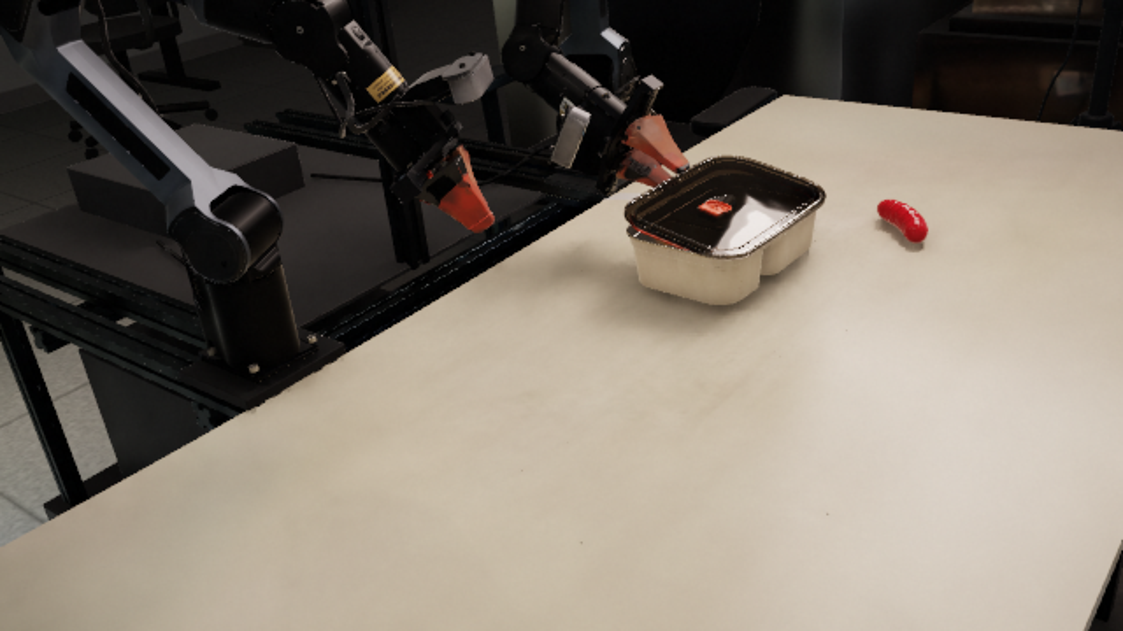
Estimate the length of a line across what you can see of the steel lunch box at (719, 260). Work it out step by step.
Physical span ~ 19.2 cm
Edge pixels: (637, 267), (801, 255)
Apparent span = sqrt((801 - 637)**2 + (267 - 255)**2) = 164 px
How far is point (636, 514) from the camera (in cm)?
78.8
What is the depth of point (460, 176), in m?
0.903
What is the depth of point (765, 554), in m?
0.736
